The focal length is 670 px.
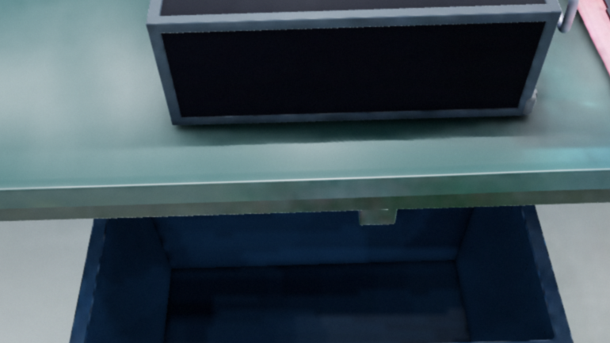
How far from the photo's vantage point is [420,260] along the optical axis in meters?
1.333

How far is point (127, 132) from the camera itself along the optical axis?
2.012 ft

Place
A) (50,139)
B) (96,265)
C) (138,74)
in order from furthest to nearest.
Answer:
(96,265) > (138,74) > (50,139)

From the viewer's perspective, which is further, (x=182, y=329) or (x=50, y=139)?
(x=182, y=329)

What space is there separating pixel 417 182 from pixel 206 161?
0.608 ft

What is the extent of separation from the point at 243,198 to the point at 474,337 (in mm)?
756

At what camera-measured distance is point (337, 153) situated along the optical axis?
59.5cm

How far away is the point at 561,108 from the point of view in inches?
24.43

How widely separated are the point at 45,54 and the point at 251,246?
0.674 meters

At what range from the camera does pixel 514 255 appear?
975 millimetres

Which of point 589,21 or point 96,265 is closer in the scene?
point 589,21

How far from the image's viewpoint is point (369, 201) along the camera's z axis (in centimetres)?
63.4

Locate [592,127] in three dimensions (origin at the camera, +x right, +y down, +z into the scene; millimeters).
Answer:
(260, -39, 606)

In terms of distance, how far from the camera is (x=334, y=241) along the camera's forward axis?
1269mm

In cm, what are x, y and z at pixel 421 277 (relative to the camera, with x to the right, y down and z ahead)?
(22.6, 20.6, 131.4)

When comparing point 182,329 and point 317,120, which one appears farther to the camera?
point 182,329

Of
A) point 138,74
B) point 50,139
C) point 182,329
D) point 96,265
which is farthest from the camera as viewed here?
point 182,329

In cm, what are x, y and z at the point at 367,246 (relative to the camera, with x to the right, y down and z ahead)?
(11.9, 14.3, 128.7)

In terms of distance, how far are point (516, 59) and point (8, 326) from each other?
3.602 feet

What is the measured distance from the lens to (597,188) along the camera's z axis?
599 mm

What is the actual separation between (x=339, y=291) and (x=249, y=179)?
2.502 ft

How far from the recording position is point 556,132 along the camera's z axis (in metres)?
0.604

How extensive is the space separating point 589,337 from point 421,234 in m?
0.357
